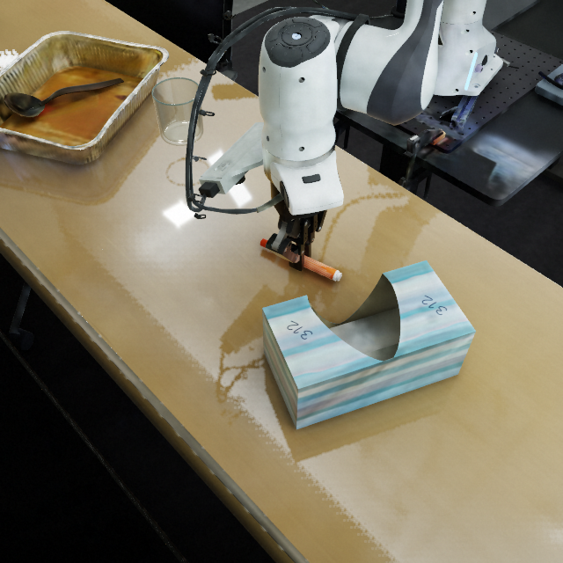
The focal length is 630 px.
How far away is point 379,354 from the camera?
31.66 inches

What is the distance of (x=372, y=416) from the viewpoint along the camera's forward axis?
76.5cm

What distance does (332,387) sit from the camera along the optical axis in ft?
2.315

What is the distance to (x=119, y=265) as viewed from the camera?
0.924 m

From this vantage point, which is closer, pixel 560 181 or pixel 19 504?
pixel 19 504

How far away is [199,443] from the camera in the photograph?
2.434ft

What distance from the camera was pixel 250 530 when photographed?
741mm

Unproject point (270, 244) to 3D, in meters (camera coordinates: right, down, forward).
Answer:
(-0.014, -0.048, 0.818)

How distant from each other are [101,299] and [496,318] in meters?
0.550

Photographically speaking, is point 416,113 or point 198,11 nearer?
point 416,113

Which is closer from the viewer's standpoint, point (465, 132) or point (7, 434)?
point (465, 132)

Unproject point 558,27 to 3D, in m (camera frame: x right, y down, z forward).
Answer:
(0.677, -0.621, 1.532)

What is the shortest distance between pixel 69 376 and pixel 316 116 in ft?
4.273

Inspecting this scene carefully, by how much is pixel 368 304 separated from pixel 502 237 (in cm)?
140.6

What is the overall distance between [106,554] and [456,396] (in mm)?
1014

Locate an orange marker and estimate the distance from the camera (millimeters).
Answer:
(319, 269), 896 millimeters

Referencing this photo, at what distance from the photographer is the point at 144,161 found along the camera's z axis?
1.077 m

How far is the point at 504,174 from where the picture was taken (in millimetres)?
1164

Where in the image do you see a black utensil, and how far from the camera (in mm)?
(26, 106), 1159 mm
